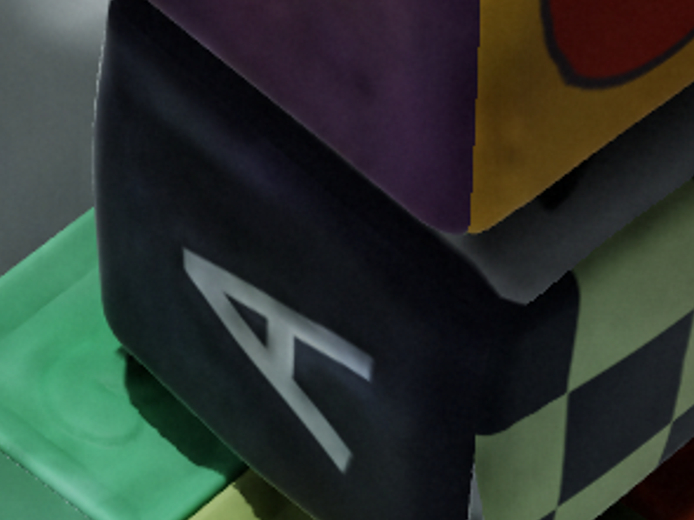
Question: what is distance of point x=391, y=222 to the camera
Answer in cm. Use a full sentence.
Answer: Point x=391, y=222 sits 48.3 cm from the camera.

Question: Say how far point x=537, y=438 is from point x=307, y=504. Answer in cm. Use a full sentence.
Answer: From point x=537, y=438 to point x=307, y=504 it is 4.4 cm.

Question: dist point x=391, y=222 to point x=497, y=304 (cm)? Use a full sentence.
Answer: A string stretched from point x=391, y=222 to point x=497, y=304 would measure 1.8 cm.

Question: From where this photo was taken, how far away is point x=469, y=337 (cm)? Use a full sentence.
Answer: The range from the camera to point x=469, y=337 is 47.9 cm.

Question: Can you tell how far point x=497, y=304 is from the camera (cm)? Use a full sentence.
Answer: From the lens, point x=497, y=304 is about 47.7 cm away.

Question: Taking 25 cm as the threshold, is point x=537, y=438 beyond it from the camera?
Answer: yep

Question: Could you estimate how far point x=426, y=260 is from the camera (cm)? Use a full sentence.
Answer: Measured from the camera, point x=426, y=260 is 48.0 cm away.

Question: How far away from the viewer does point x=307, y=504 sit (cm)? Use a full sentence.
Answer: The depth of point x=307, y=504 is 52.9 cm.

